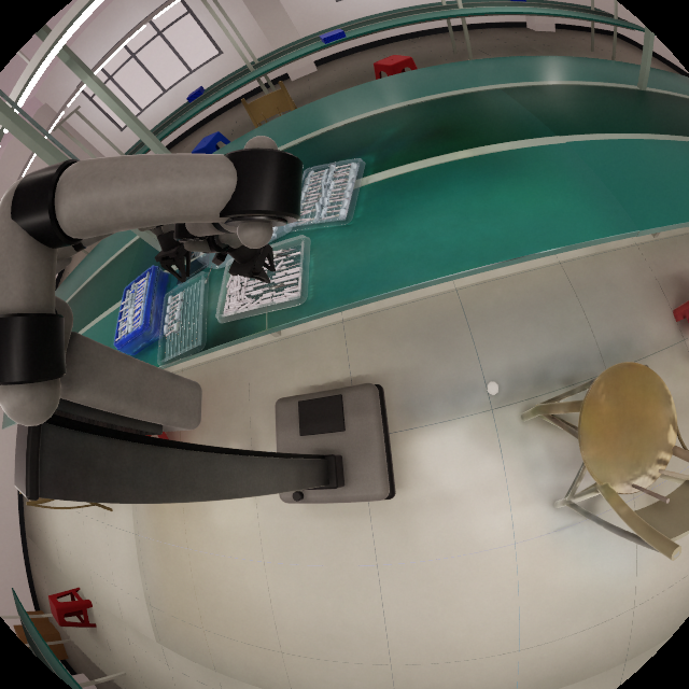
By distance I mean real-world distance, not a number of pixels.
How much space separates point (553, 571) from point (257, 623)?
1.50 meters

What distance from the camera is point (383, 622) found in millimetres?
950

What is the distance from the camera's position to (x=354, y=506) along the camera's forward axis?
1.21 m

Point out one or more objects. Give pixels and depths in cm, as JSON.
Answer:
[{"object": "clear parts tray", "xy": [301, 247], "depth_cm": 78.3}, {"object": "round wooden stool", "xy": [614, 439], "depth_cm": 58.3}]

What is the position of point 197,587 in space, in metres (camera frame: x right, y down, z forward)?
(-0.908, 1.500, 1.285)

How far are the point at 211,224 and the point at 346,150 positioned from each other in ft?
2.67

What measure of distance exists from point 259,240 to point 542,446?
1288 millimetres

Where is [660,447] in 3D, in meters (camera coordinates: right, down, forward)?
(0.934, 0.304, 0.501)

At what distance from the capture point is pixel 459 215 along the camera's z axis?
675 mm

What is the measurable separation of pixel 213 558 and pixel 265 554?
393 mm

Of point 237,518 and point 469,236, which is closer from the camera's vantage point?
point 469,236

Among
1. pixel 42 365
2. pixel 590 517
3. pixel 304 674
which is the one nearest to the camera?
pixel 42 365

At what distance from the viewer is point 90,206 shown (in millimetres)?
172

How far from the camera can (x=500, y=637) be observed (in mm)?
743

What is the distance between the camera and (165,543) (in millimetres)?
1467

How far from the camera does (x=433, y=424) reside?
4.033 ft

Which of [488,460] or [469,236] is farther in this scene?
[488,460]

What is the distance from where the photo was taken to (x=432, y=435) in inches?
47.82
